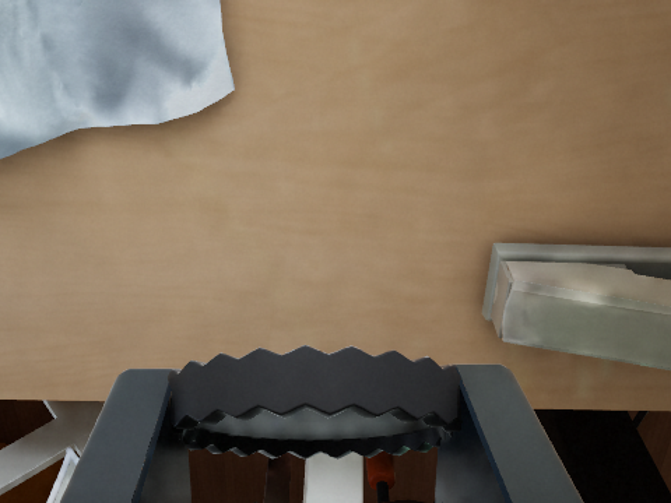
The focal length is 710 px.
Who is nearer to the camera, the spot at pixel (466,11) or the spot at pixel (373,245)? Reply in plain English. The spot at pixel (466,11) and the spot at pixel (373,245) differ in depth, and the closer of them is the spot at pixel (466,11).
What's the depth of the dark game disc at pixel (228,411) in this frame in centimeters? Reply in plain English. The image puts the dark game disc at pixel (228,411) at a depth of 6.3 cm.
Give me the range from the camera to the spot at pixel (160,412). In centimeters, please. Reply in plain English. The spot at pixel (160,412) sits 6.6 cm from the camera.
